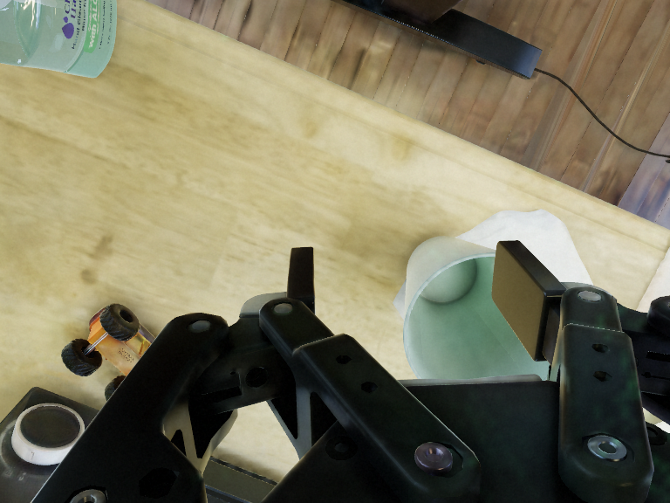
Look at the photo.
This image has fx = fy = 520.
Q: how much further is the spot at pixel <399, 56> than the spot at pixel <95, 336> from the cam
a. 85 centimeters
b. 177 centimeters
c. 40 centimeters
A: a
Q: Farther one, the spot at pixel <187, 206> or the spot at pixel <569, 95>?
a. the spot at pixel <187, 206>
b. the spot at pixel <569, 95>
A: b
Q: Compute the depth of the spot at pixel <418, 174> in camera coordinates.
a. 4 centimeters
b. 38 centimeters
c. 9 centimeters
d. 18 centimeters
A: b
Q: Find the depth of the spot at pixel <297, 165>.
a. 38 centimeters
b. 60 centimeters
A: a
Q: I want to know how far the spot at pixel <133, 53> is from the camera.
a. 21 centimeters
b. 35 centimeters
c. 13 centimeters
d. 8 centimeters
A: b
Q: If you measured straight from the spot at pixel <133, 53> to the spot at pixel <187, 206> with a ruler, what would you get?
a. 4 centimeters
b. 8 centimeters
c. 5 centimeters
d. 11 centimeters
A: d
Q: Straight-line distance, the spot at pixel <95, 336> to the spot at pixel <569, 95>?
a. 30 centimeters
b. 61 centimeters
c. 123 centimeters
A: c
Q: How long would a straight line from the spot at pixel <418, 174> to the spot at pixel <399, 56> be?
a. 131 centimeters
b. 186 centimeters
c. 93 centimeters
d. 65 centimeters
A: c
